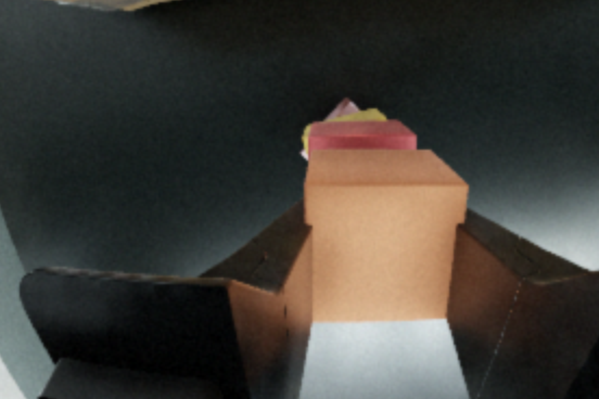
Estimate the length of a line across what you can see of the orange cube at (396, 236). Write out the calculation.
Actual size ≈ 3.1 cm
Edges: (313, 236), (455, 236)
Size in the image = 455 - 313 = 142 px
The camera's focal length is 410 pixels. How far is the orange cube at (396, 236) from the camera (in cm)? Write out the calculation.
Depth = focal length * actual size / size in the image = 410 * 3.1 / 142 = 9.0 cm
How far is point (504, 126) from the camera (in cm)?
22.9
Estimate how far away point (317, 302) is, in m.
0.092
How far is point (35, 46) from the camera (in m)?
0.214
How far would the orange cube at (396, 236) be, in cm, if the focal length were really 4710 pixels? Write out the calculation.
Depth = focal length * actual size / size in the image = 4710 * 3.1 / 142 = 102.8 cm
